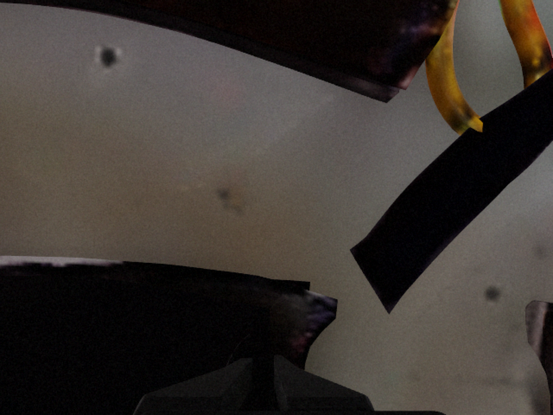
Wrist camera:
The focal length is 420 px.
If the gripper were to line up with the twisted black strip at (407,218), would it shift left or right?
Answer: Hmm, right.
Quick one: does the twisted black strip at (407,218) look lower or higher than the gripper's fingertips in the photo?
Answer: In the photo, the twisted black strip at (407,218) appears higher than the gripper's fingertips.
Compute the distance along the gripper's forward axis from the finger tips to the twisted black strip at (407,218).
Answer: Something like 1.0 in.
